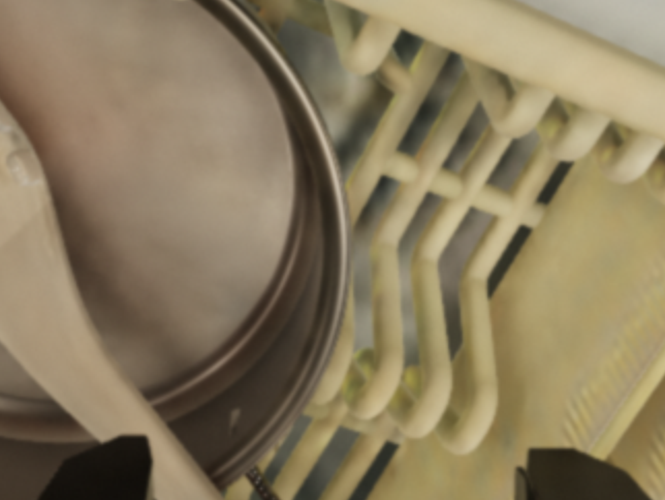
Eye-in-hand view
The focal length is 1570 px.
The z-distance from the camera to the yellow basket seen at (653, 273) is 8.9 inches.
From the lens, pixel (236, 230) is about 9.8 inches away.
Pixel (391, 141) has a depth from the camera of 9.6 inches.
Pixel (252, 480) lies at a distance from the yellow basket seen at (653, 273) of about 2.6 inches.
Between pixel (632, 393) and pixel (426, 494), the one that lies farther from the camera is pixel (426, 494).
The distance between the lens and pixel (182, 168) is 9.7 inches.
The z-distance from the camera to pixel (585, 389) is 9.2 inches.
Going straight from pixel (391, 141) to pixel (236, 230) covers 1.1 inches.
